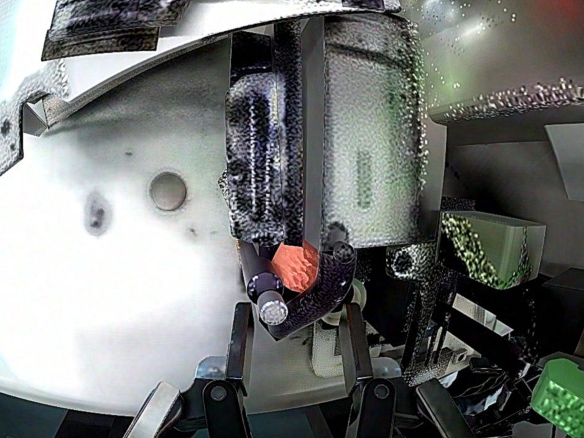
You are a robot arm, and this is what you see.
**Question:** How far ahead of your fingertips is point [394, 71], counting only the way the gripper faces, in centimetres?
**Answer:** 3.7 centimetres

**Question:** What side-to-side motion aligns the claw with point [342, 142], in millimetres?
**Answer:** 15 millimetres to the right

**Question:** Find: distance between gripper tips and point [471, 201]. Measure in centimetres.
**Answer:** 11.8 centimetres

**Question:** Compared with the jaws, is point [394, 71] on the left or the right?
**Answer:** right

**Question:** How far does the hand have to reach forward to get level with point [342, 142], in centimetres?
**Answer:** 1.7 centimetres

